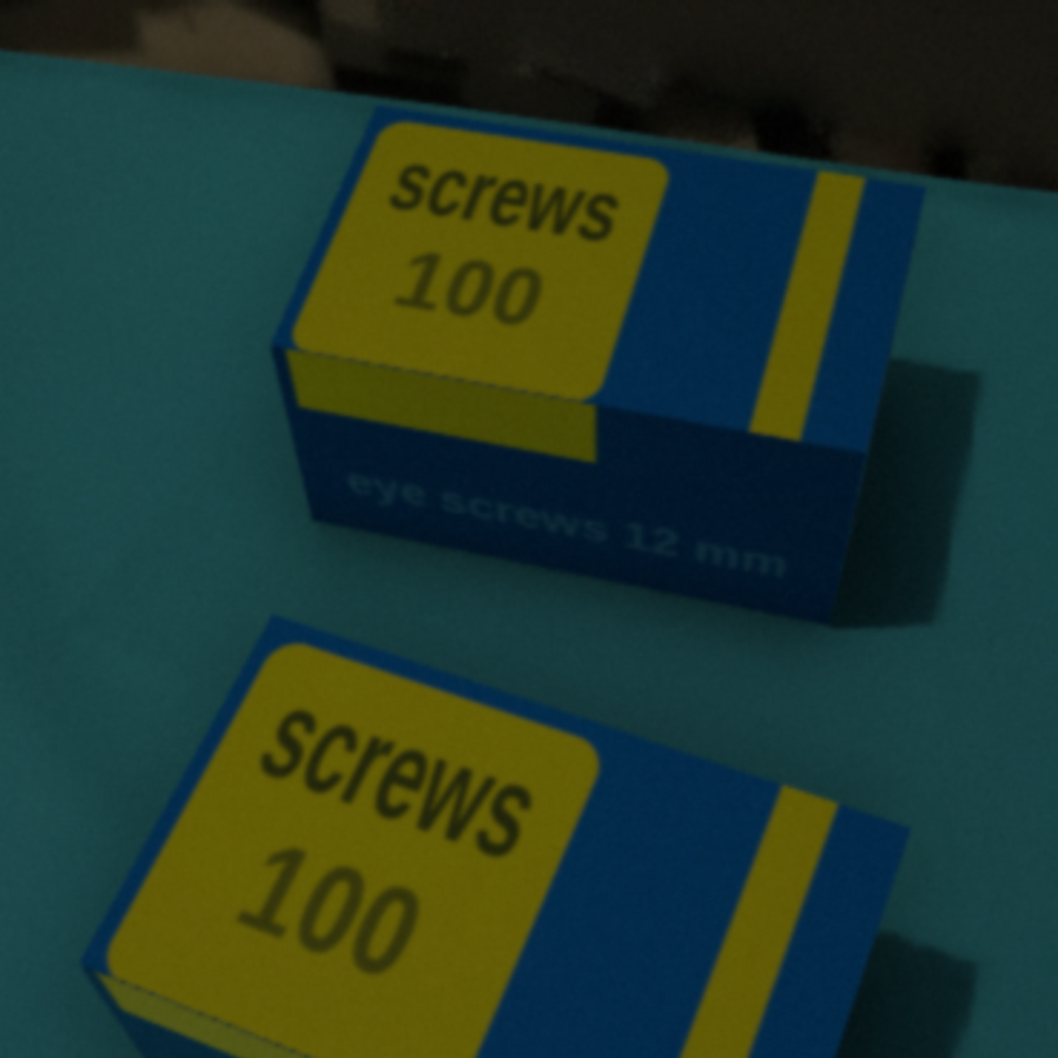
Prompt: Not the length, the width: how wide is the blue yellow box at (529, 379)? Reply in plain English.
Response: The real-world width of the blue yellow box at (529, 379) is close to 5.9 cm.

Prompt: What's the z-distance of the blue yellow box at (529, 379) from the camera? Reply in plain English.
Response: The blue yellow box at (529, 379) lies at roughly 17.1 cm from the camera.

